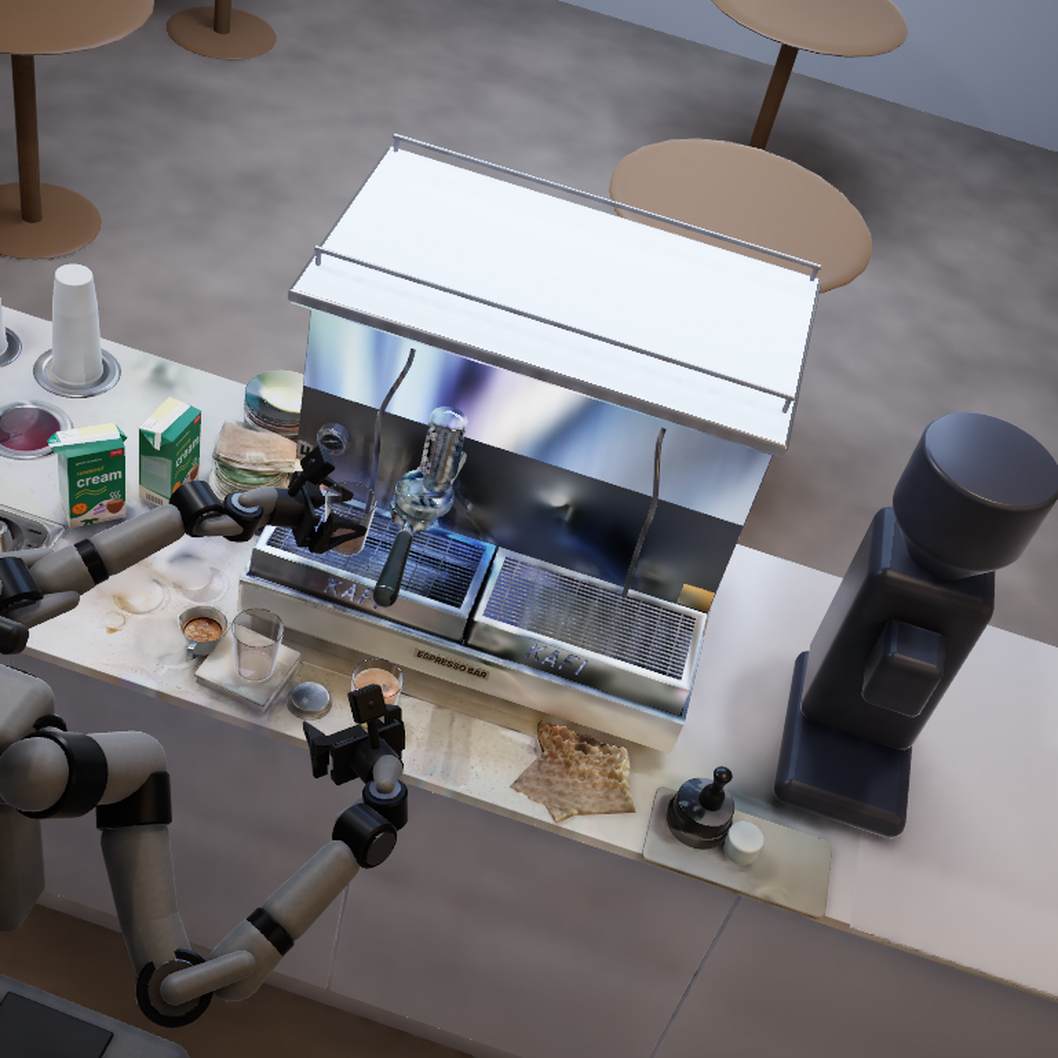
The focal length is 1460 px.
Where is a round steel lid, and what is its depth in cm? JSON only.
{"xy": [316, 697], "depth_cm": 222.4}
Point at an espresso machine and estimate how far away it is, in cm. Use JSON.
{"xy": [433, 296], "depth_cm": 201.2}
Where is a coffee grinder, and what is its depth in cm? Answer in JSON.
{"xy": [857, 708], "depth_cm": 226.5}
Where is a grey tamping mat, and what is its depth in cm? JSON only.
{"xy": [794, 857], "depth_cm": 218.9}
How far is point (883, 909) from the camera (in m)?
2.163
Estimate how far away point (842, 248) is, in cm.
368.8
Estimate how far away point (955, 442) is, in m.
1.994
